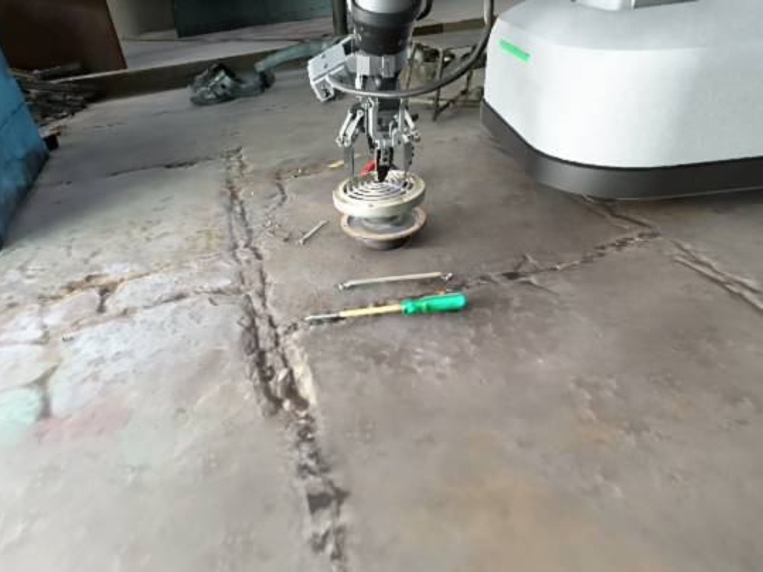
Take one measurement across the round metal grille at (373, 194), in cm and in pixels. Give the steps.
Real span ≈ 14.0 cm
Endpoints: (334, 197), (424, 191)
Span in the image = √((424 − 334)² + (197 − 191)²) = 90 px
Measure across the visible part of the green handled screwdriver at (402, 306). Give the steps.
Real span ≈ 21.6 cm
Endpoints: (305, 319), (466, 299)
Span in the image = √((466 − 305)² + (319 − 299)²) = 162 px
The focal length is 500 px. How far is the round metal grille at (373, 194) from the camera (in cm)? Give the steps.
Distance from the camera = focal length × real span ÷ span in the image = 500 × 14.0 ÷ 90 = 77.8 cm
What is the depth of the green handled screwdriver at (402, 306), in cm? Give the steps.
Distance from the camera = focal length × real span ÷ span in the image = 500 × 21.6 ÷ 162 = 66.7 cm
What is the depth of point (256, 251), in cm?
87.3
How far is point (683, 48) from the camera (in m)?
0.628
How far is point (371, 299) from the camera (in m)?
0.709
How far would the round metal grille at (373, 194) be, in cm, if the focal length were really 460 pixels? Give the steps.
Distance from the camera = focal length × real span ÷ span in the image = 460 × 14.0 ÷ 90 = 71.6 cm
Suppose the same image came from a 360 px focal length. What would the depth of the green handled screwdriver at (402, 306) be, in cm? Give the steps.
Distance from the camera = focal length × real span ÷ span in the image = 360 × 21.6 ÷ 162 = 48.0 cm
